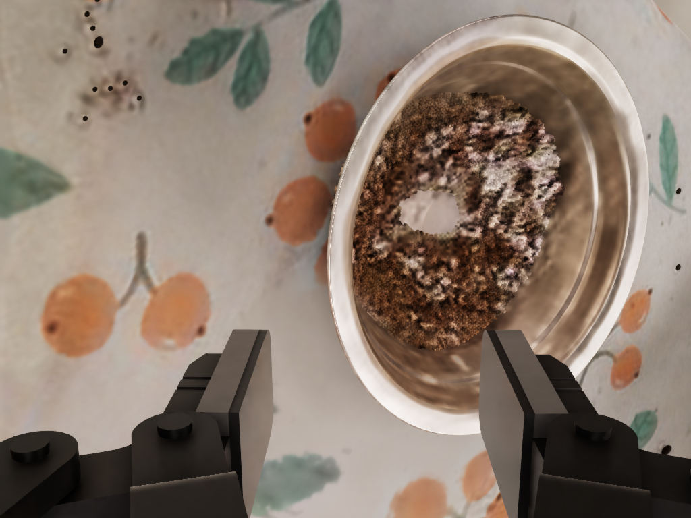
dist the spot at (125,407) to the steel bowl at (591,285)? 0.168 metres.
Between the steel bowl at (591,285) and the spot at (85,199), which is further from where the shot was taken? The steel bowl at (591,285).
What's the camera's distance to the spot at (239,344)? 0.143 metres.
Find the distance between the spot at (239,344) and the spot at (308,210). 0.123 metres.
